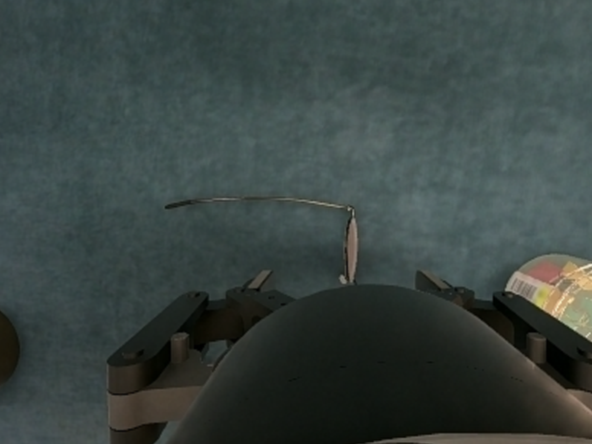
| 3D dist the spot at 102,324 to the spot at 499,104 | 0.405 metres |
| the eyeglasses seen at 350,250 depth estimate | 0.218 metres |
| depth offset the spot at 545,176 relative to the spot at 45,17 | -0.052 metres |
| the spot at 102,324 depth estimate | 0.298 metres |
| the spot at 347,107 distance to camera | 0.249 metres |
